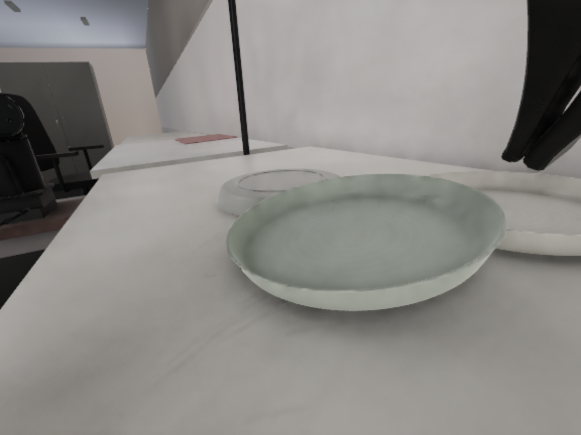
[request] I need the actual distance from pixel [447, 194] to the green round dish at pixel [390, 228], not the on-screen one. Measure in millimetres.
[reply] 58 millimeters
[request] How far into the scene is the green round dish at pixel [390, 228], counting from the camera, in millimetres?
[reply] 217 millimeters
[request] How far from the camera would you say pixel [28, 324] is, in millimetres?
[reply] 156 millimeters
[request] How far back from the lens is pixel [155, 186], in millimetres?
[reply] 486 millimeters
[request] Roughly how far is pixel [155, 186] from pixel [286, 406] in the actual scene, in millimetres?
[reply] 468 millimeters
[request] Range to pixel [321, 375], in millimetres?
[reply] 124 millimeters
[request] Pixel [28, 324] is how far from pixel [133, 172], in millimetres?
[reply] 562 millimeters
